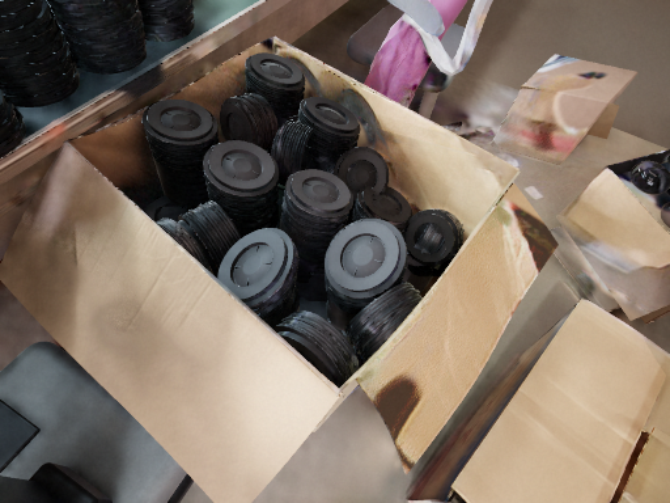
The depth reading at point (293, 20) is 42.2 in.
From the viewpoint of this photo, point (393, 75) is 44.4 in away.
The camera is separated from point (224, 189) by 23.9 in.
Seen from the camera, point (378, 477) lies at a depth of 38.8 in.
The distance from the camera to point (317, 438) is 40.2 in.
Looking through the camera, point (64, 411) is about 32.3 in away.
